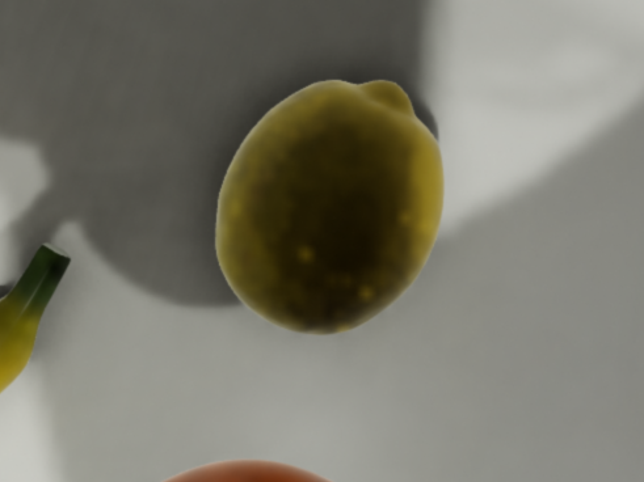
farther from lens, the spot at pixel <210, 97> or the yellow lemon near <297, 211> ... spot at pixel <210, 97>
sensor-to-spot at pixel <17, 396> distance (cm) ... 20.3
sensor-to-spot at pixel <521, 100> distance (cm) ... 19.5
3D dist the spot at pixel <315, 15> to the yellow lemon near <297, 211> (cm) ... 6.5
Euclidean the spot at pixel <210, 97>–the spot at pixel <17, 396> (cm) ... 11.2
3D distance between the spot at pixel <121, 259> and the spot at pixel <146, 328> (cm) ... 2.3
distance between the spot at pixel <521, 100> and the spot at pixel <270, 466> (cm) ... 12.4
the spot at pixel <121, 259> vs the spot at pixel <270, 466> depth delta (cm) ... 7.3
